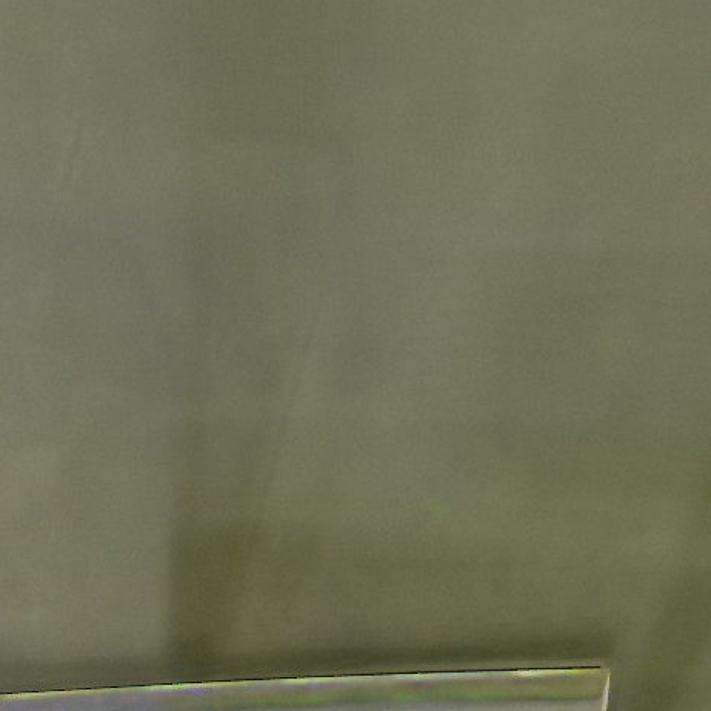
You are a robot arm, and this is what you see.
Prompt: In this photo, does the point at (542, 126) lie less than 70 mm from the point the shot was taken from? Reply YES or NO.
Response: NO

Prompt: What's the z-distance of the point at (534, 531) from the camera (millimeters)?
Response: 128 mm

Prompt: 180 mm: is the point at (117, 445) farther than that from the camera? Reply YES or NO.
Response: NO

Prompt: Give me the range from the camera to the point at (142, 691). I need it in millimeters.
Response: 129 mm

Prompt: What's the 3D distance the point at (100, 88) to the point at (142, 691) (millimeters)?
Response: 92 mm

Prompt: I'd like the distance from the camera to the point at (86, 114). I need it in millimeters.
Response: 110 mm

